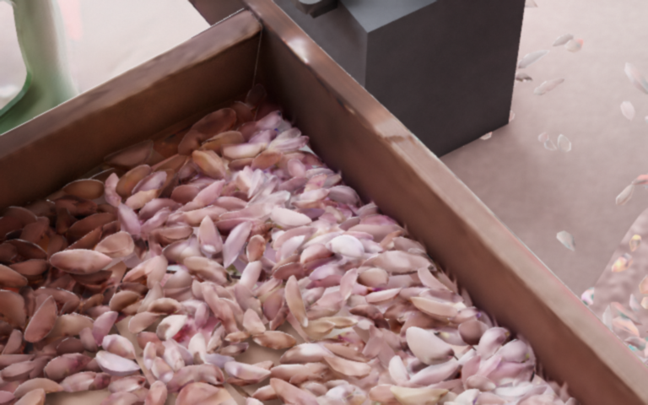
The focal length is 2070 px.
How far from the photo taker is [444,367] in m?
1.093

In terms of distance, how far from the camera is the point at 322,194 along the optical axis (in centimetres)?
118.1

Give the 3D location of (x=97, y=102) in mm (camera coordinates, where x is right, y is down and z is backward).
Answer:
(-126, -56, -1154)

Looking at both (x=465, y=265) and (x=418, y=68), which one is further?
(x=418, y=68)

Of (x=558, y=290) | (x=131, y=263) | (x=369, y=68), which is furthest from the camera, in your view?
(x=369, y=68)

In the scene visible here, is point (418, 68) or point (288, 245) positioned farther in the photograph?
point (418, 68)

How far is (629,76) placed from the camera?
5.446 ft

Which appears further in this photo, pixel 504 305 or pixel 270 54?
pixel 270 54

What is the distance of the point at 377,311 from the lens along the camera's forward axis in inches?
44.08

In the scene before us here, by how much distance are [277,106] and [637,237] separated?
43.3cm

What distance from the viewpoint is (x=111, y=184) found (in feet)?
3.847

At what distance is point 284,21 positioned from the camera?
1.198m

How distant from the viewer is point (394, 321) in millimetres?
1132

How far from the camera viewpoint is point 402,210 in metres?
1.151

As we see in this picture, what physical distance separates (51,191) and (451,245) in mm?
232

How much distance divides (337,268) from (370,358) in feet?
0.188

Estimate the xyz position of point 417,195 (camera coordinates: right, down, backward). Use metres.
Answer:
(0.051, -0.004, -1.133)

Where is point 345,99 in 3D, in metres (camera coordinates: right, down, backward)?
(0.012, -0.058, -1.157)

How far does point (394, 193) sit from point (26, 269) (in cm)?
20.7

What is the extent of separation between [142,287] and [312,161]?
137mm

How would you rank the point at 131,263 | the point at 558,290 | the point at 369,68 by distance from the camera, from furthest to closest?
the point at 369,68 > the point at 131,263 > the point at 558,290

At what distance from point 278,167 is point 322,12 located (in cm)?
28.0

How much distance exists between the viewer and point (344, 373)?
1096mm
